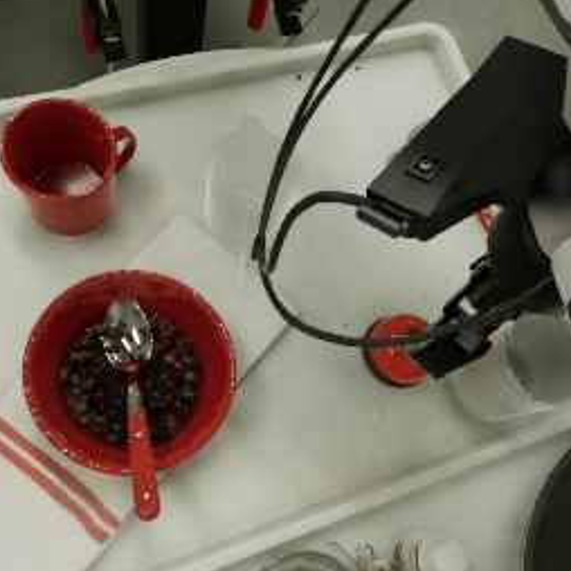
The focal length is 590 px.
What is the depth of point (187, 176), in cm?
56.4
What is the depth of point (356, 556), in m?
0.516
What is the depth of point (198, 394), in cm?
50.6
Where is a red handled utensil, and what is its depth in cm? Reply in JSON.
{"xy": [138, 421], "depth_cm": 44.7}
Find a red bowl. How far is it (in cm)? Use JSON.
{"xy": [59, 426], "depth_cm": 45.1}
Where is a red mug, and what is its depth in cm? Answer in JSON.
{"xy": [77, 171], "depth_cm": 54.4}
